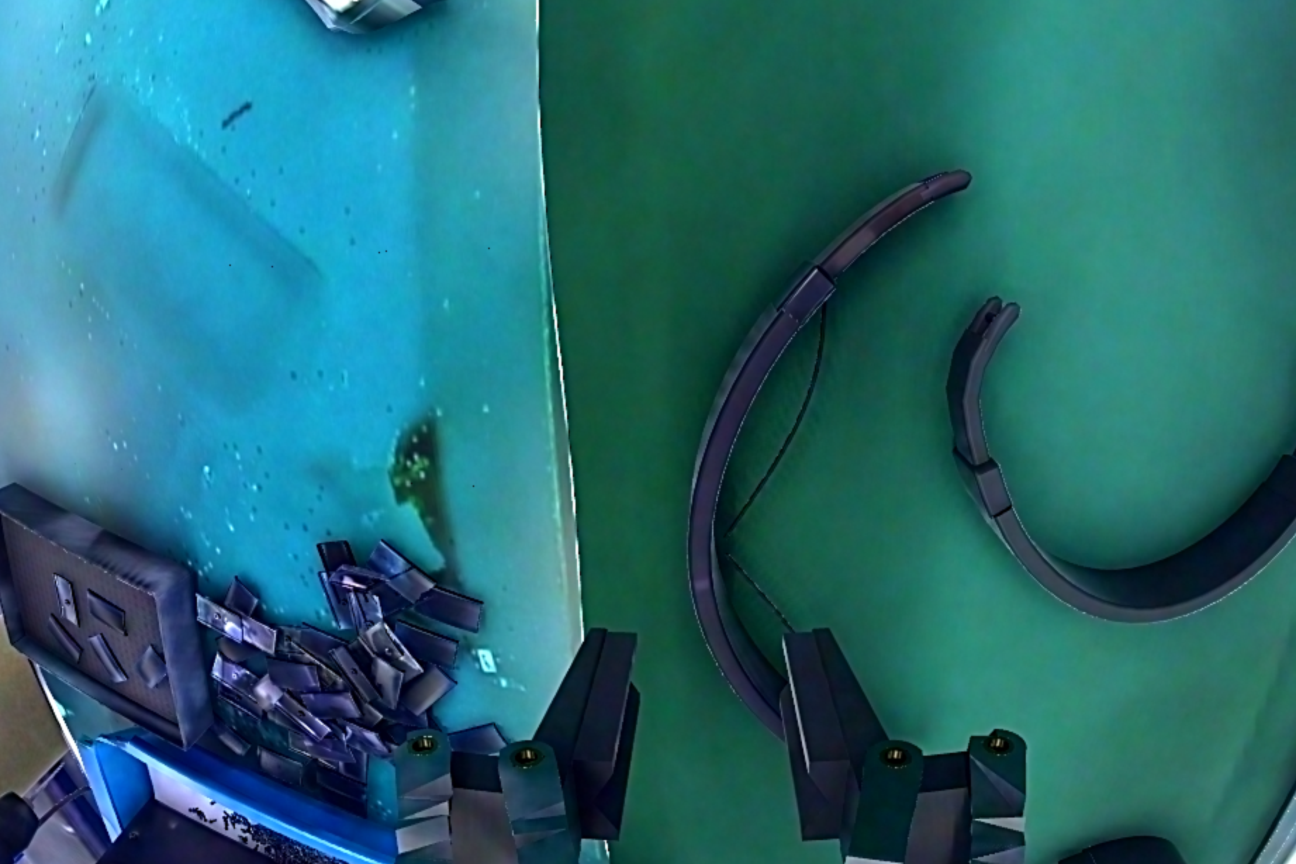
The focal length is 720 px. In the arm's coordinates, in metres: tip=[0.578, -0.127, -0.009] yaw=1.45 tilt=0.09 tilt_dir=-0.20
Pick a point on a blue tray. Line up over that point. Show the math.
Blue tray: at (120, 794)
Going straight down, the gripper lands at: (710, 575)
Gap right in the image ≈ -0.346 m
Gap up in the image ≈ -0.189 m
Image right, in the arm's axes = (cos(yaw), sin(yaw)) = (cos(1.45), sin(1.45)) = (0.121, 0.993)
Image up, in the arm's axes = (-sin(yaw), cos(yaw)) = (-0.993, 0.121)
Move = gap right × image right + gap up × image up = -0.346 × (0.121, 0.993) + (-0.189) × (-0.993, 0.121) = (0.146, -0.366) m
Goal = tip + move = (0.578, -0.127) + (0.146, -0.366) = (0.724, -0.493) m
Distance to move = √(0.146² + (-0.366)²) = 0.394 m
Lined up before moving (within 0.02 m)? 0.394 ≥ 0.02, so no
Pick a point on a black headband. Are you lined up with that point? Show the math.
Black headband: at (733, 666)
Going straight down, the gripper lands at: (710, 575)
Gap right in the image ≈ 0.008 m
Gap up in the image ≈ -0.036 m
Image right, in the arm's axes = (cos(yaw), sin(yaw)) = (cos(1.45), sin(1.45)) = (0.121, 0.993)
Image up, in the arm's axes = (-sin(yaw), cos(yaw)) = (-0.993, 0.121)
Move = gap right × image right + gap up × image up = 0.008 × (0.121, 0.993) + (-0.036) × (-0.993, 0.121) = (0.037, 0.004) m
Goal = tip + move = (0.578, -0.127) + (0.037, 0.004) = (0.615, -0.123) m
Distance to move = √(0.037² + 0.004²) = 0.037 m
Lined up (within 0.02 m)? 0.037 ≥ 0.02, so no
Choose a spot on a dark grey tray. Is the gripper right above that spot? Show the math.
Dark grey tray: at (35, 552)
Going straight down, the gripper lands at: (710, 575)
Gap right in the image ≈ -0.351 m
Gap up in the image ≈ -0.035 m, ignoring height (the point only appears above the landing spot because of the viewpoint)
Image right, in the arm's axes = (cos(yaw), sin(yaw)) = (cos(1.45), sin(1.45)) = (0.121, 0.993)
Image up, in the arm's axes = (-sin(yaw), cos(yaw)) = (-0.993, 0.121)
Move = gap right × image right + gap up × image up = -0.351 × (0.121, 0.993) + (-0.035) × (-0.993, 0.121) = (-0.008, -0.353) m
Goal = tip + move = (0.578, -0.127) + (-0.008, -0.353) = (0.570, -0.480) m
Distance to move = √((-0.008)² + (-0.353)²) = 0.353 m
Lined up (within 0.02 m)? 0.353 ≥ 0.02, so no
